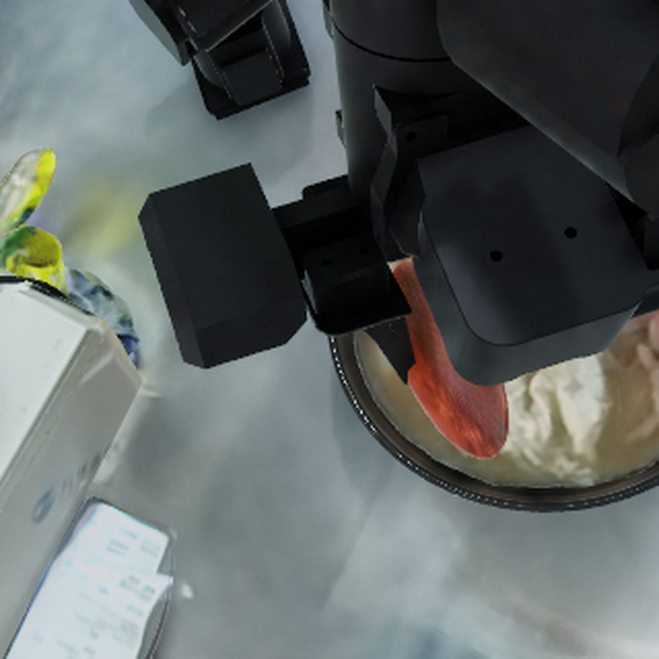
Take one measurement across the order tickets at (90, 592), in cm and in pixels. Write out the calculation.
Physical size ~ 7.1 cm
Opposite edges: (43, 573), (164, 623)
Size in the image = sqrt((164 - 43)**2 + (623 - 573)**2) = 131 px
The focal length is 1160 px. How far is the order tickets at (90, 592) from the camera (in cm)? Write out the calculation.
Distance = focal length * physical size / size in the image = 1160 * 7.1 / 131 = 62.9 cm
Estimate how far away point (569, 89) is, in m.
0.23
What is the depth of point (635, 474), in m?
0.51
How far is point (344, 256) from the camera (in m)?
0.35
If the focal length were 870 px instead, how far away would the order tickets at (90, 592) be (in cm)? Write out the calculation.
Distance = focal length * physical size / size in the image = 870 * 7.1 / 131 = 47.2 cm
